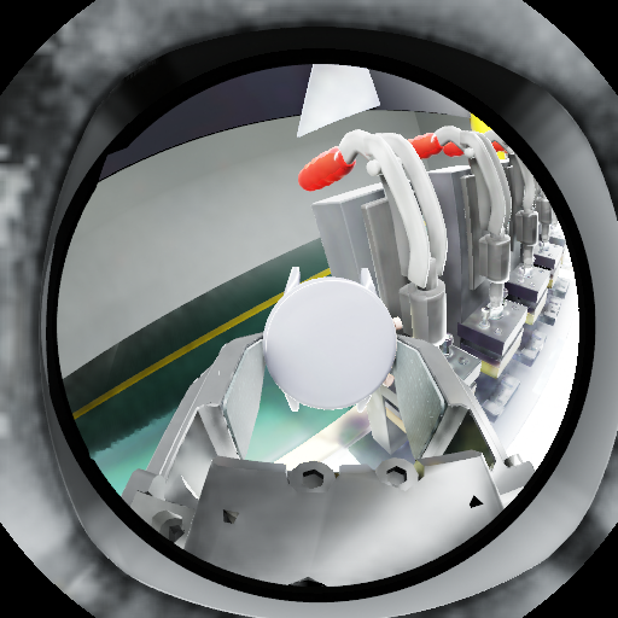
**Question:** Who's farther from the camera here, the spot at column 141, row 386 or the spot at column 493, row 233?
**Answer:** the spot at column 141, row 386

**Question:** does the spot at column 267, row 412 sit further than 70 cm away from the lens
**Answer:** no

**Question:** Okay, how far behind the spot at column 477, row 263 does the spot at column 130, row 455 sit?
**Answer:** 13.7 cm

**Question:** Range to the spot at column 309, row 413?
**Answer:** 32.8 cm

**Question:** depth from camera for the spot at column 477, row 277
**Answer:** 18.6 cm

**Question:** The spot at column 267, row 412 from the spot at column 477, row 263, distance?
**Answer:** 32.1 cm

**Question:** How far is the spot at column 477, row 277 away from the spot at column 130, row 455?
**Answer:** 54.2 cm

